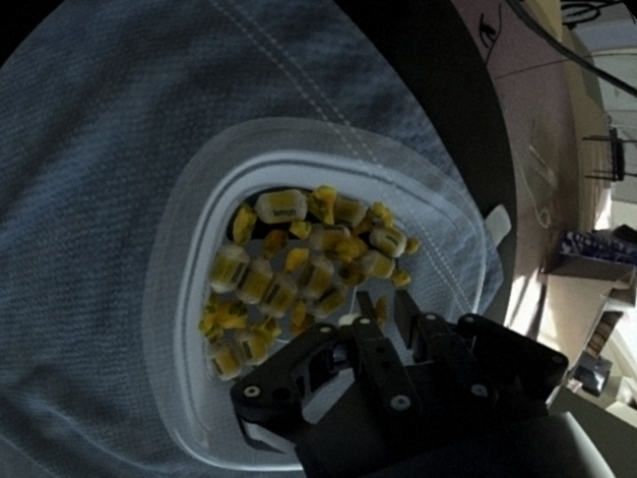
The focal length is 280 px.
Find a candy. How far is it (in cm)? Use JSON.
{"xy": [322, 204], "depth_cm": 13.7}
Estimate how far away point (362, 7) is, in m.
0.130
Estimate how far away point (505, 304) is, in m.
0.262
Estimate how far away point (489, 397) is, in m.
0.065
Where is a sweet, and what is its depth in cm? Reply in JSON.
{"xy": [317, 265], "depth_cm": 14.5}
